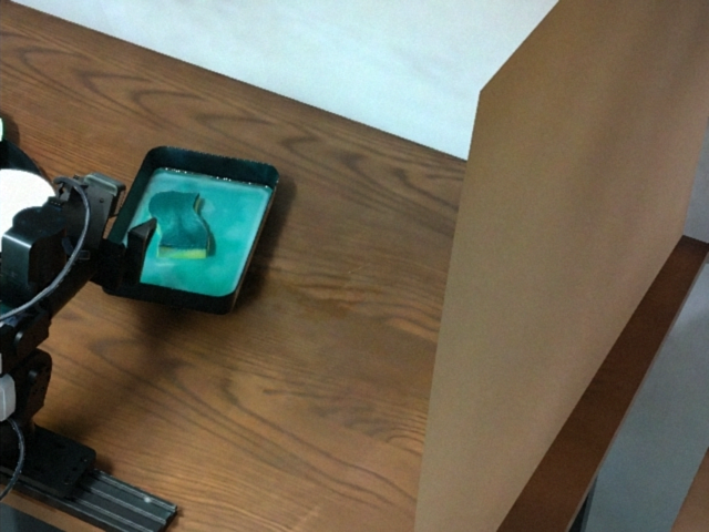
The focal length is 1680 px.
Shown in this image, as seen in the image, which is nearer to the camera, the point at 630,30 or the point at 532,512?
the point at 630,30

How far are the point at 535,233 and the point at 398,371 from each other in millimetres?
542

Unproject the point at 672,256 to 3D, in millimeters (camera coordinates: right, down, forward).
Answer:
(427, -13, 2249)

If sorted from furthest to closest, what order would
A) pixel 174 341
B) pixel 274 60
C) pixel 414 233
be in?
1. pixel 274 60
2. pixel 414 233
3. pixel 174 341

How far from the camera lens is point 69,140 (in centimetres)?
236.3

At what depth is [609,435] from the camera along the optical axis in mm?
2011

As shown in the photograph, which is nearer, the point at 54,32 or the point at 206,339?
the point at 206,339

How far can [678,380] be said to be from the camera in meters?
2.458

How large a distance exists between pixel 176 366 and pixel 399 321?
0.290 m

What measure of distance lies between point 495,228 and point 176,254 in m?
0.826

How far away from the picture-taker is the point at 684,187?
2177 mm

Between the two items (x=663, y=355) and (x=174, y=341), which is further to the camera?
(x=663, y=355)

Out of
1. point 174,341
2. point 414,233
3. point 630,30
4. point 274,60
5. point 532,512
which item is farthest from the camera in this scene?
point 274,60

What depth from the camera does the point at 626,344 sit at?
6.969 ft

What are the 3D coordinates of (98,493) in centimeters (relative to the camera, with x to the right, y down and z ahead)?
(-28.9, 25.6, 189.0)

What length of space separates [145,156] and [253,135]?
0.185 metres

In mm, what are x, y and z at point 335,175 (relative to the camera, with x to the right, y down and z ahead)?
(-27, -126, 2336)

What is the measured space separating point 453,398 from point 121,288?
27.95 inches

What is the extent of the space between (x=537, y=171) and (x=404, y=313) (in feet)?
2.254

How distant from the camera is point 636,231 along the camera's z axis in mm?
2001

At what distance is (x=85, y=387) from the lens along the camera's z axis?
2.023 metres

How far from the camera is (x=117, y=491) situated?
1.887 meters

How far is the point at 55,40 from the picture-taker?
8.315ft
